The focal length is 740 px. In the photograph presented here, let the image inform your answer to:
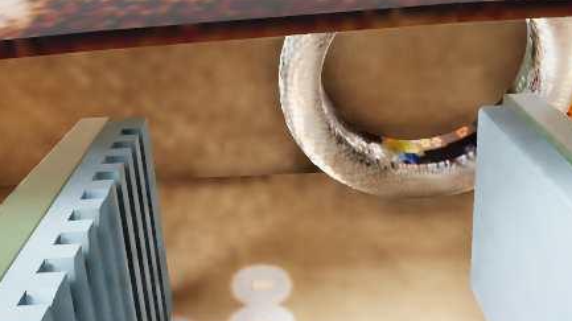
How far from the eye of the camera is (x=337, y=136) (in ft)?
0.326

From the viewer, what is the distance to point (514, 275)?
0.227ft

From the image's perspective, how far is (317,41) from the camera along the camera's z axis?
8.9cm

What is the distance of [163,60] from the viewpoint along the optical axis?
101 mm

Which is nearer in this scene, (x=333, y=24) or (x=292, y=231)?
(x=333, y=24)

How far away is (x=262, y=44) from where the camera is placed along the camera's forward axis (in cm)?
10.0

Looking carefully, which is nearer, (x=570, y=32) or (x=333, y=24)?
(x=333, y=24)

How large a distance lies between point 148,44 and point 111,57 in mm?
64

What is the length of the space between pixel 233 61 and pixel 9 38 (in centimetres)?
6.4

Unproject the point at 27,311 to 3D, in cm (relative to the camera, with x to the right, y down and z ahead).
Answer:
(-1.5, 0.9, 4.4)

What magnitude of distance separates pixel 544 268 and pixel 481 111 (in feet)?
0.074

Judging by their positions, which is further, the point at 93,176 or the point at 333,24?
the point at 93,176

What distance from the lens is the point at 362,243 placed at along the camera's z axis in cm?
10.0

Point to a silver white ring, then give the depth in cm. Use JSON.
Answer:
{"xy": [332, 132], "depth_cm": 9.9}

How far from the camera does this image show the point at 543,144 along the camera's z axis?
6.7cm

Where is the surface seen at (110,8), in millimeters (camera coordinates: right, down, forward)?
(-10, -8, 40)

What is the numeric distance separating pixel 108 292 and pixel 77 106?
51 millimetres

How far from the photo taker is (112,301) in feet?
0.197
